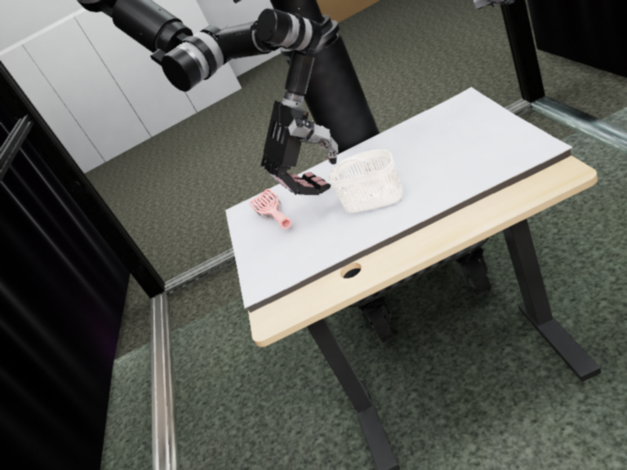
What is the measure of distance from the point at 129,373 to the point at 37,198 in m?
0.858

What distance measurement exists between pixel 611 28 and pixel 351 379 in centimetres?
192.5

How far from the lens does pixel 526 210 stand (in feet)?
3.951

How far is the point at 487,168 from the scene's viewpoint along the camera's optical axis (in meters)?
1.343

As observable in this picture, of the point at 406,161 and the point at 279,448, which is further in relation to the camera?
the point at 279,448

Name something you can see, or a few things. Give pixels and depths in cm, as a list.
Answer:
- white slotted basket (385,174): 133.1 cm
- pink hairbrush (273,210): 154.8 cm

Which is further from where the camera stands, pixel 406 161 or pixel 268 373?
pixel 268 373

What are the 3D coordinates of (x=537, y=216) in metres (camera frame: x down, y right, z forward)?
(-0.069, 0.846, 2.189)

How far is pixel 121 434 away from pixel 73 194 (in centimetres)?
101.6

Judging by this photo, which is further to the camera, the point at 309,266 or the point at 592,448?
the point at 592,448

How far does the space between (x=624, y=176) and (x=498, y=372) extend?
984 mm

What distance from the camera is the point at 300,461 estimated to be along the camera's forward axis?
1758 millimetres

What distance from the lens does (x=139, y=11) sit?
1420 millimetres

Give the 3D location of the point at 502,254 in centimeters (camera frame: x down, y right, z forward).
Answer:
(7.3, 68.6, 210.4)

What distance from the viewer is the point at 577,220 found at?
2.085 m

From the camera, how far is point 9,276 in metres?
2.090

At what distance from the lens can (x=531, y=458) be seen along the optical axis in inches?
58.20

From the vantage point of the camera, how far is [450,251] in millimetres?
1212
